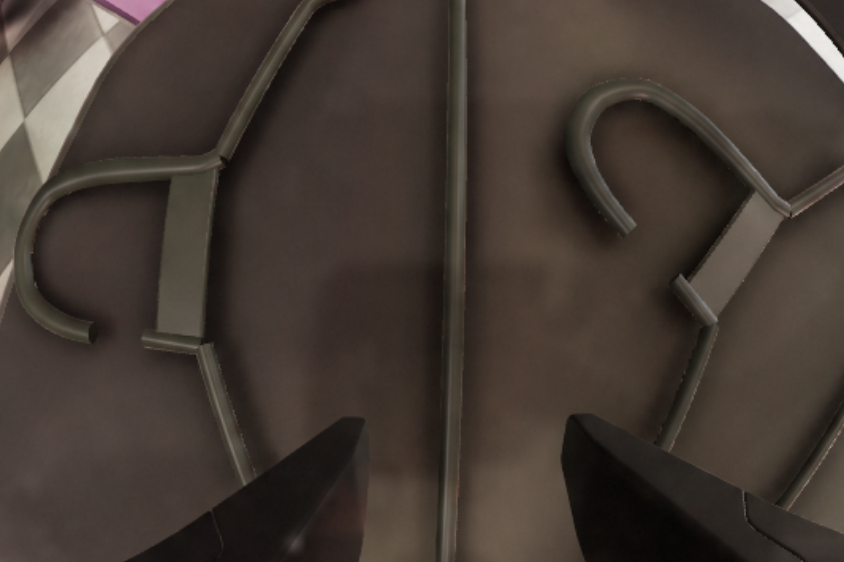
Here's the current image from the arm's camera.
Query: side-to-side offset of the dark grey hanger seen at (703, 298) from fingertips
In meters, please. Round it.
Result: right by 0.09 meters
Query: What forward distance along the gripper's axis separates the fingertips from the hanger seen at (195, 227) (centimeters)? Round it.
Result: about 7 centimeters
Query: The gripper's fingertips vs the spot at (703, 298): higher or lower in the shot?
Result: lower
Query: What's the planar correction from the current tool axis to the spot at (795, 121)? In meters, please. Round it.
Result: right by 0.16 meters and up by 0.08 meters
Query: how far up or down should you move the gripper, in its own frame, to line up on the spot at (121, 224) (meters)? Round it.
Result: up by 0.03 meters
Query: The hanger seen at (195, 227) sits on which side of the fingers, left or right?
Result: left
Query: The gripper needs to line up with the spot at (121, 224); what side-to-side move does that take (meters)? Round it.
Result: left by 0.11 meters
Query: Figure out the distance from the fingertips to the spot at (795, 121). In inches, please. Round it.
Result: about 8 inches
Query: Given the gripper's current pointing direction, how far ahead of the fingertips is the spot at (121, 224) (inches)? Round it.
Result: about 3 inches
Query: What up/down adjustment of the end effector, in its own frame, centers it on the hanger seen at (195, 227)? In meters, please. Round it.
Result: up by 0.03 meters
